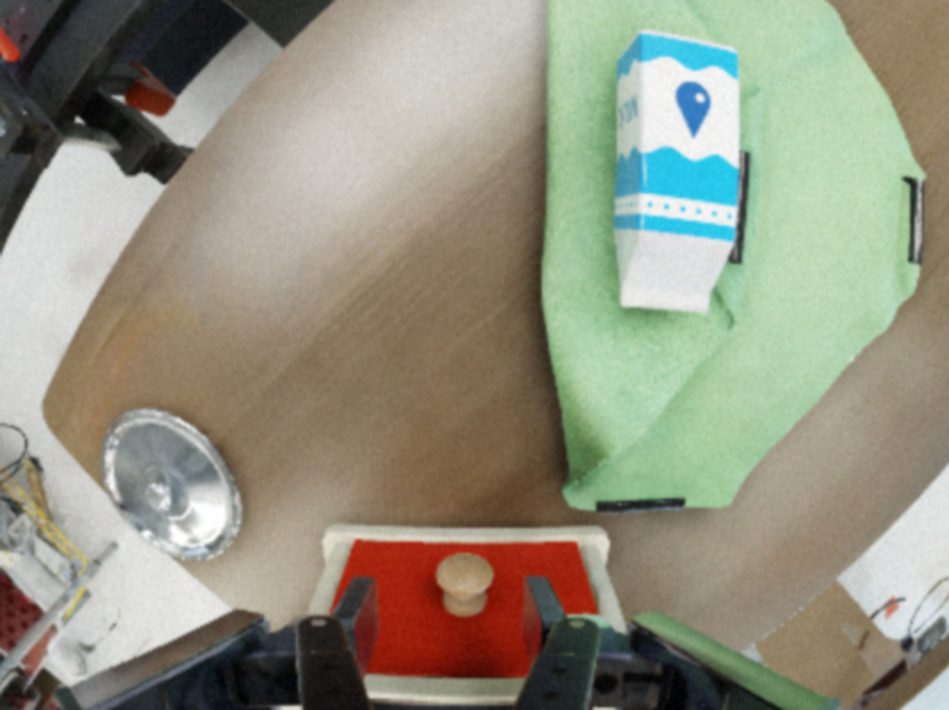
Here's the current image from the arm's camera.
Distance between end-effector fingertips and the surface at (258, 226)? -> 17.6 centimetres
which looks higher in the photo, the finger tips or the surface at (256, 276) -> the surface at (256, 276)
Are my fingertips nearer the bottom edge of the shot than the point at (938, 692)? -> no
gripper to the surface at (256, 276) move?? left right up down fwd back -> 9.0 centimetres left, 12.4 centimetres up and 5.4 centimetres forward
